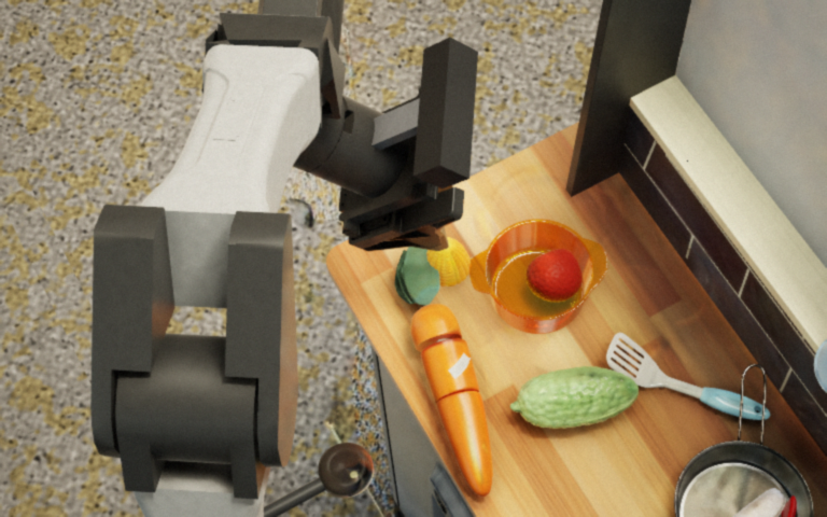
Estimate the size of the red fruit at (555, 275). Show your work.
Real span: about 4.2 cm
Edge pixels: (529, 289), (579, 264)
Apparent span = sqrt((579 - 529)^2 + (289 - 264)^2) = 56 px
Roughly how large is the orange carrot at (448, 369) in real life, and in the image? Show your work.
Real span: about 4.0 cm
Edge pixels: (441, 341), (455, 392)
Apparent span = sqrt((455 - 441)^2 + (392 - 341)^2) = 53 px
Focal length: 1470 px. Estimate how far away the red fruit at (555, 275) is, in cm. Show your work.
Distance from the camera = focal length * real span / apparent span = 1470 * 4.2 / 56 = 110.2 cm
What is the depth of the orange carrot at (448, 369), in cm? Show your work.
Distance from the camera = focal length * real span / apparent span = 1470 * 4.0 / 53 = 110.9 cm
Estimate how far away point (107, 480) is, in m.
1.637
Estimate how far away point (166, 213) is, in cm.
70.1
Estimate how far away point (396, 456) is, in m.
1.419
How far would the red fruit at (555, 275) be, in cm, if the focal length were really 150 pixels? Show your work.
Distance from the camera = focal length * real span / apparent span = 150 * 4.2 / 56 = 11.2 cm
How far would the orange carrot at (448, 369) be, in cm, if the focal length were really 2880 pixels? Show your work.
Distance from the camera = focal length * real span / apparent span = 2880 * 4.0 / 53 = 217.4 cm
